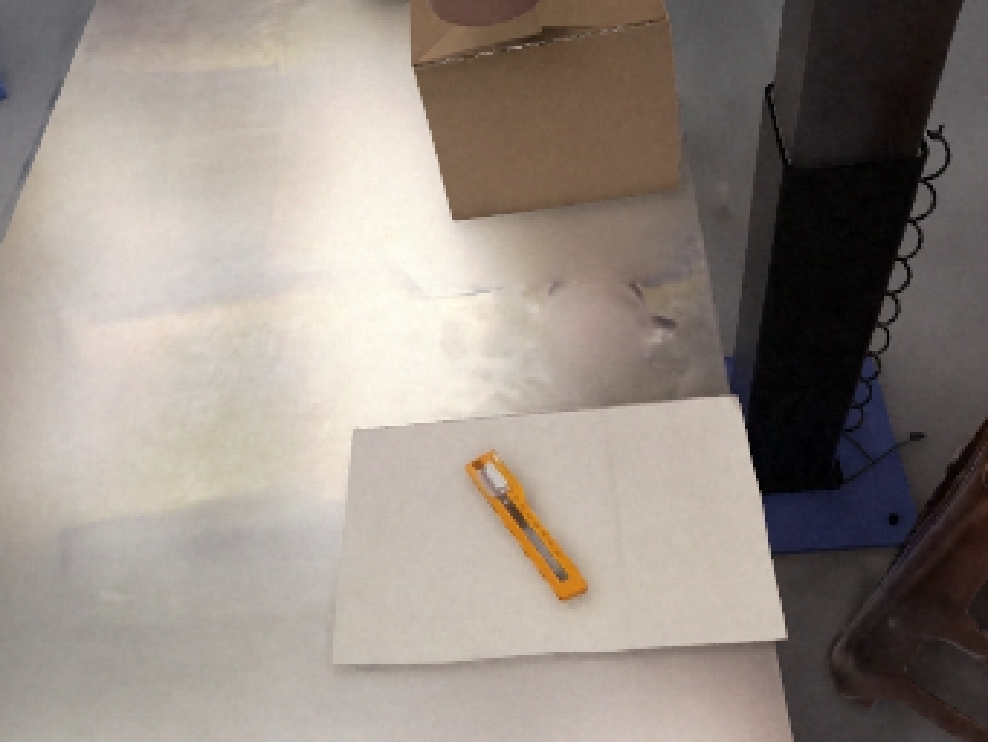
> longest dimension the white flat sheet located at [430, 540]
36.4 centimeters
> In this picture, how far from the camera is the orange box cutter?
83.9 centimeters
